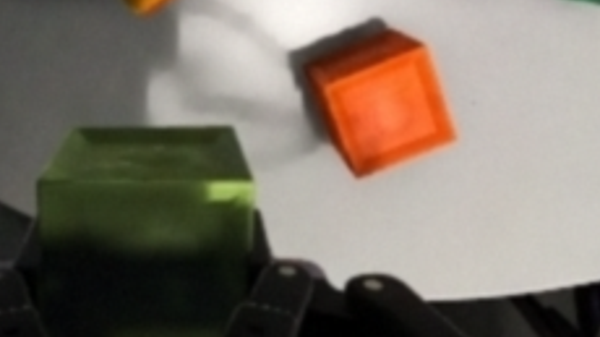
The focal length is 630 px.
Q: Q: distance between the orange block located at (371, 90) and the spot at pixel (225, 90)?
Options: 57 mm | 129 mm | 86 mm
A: 86 mm
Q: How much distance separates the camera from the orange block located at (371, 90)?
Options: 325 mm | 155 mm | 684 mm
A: 325 mm
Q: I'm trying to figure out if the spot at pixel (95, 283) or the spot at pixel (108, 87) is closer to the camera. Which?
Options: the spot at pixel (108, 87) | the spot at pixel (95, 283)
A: the spot at pixel (95, 283)
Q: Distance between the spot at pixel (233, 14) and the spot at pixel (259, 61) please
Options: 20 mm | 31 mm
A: 31 mm
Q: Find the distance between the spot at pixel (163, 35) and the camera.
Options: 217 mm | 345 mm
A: 345 mm
